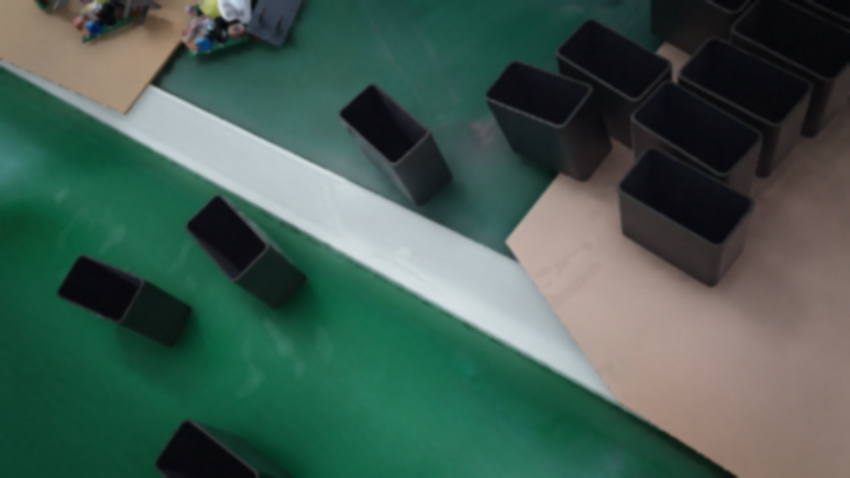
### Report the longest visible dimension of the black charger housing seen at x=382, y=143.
The true length of the black charger housing seen at x=382, y=143, not its pixel size, is 7.2 centimetres.

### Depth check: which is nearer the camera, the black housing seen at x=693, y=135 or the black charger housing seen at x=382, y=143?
Weighing the black housing seen at x=693, y=135 against the black charger housing seen at x=382, y=143 for camera distance, the nearer is the black housing.

